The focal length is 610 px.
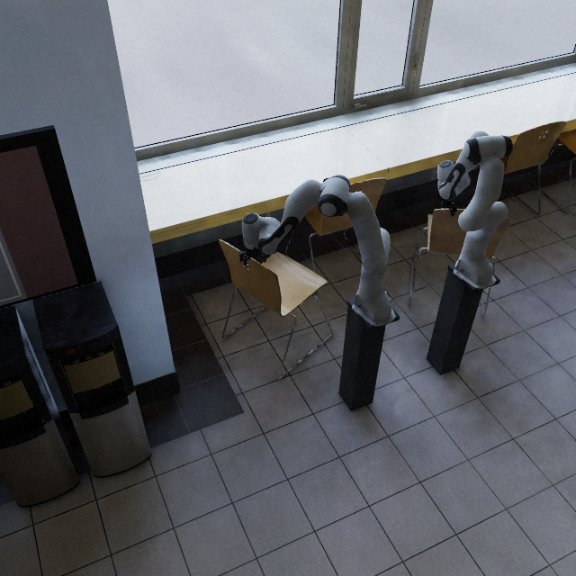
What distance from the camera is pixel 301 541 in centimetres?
288.1

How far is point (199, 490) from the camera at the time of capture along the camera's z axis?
3.07 m

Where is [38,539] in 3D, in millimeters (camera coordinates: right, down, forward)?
(-1168, 1176, 2875)

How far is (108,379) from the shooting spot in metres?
2.67

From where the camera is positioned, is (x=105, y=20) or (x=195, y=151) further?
(x=195, y=151)

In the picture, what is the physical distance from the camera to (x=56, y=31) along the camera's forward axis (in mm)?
2048

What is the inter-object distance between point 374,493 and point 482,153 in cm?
171.3

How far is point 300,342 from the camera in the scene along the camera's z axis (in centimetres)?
379.5

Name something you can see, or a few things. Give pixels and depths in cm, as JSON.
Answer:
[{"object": "dispenser", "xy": [98, 364], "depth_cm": 258.5}, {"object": "wooden chair", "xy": [298, 284], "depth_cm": 351.3}]

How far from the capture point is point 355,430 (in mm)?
3330

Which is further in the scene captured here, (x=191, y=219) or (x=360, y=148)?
(x=360, y=148)

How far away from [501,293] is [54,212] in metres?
2.93

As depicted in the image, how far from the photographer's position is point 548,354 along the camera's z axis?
3.74 metres

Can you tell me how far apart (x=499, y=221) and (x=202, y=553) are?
2.08 metres

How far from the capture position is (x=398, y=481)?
310.9cm

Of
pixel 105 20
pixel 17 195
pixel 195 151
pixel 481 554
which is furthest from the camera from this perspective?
pixel 195 151

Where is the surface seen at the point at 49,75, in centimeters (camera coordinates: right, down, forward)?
(-82.5, -73.5, 212.3)

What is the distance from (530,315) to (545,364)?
0.42 metres
